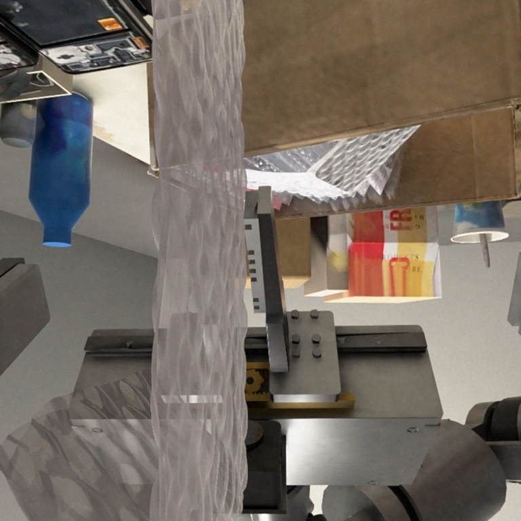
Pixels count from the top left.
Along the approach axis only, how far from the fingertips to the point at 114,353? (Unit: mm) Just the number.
100
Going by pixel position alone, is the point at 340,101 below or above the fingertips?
Above
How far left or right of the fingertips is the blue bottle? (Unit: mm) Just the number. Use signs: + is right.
-195
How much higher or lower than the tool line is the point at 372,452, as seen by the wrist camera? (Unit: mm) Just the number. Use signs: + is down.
+118
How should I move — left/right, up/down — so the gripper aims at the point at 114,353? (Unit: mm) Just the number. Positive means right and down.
(-68, +80)
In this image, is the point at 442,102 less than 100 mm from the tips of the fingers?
No
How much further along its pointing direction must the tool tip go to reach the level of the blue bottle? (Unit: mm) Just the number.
345
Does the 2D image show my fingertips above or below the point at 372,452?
Above
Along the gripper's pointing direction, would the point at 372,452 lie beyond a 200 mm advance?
No
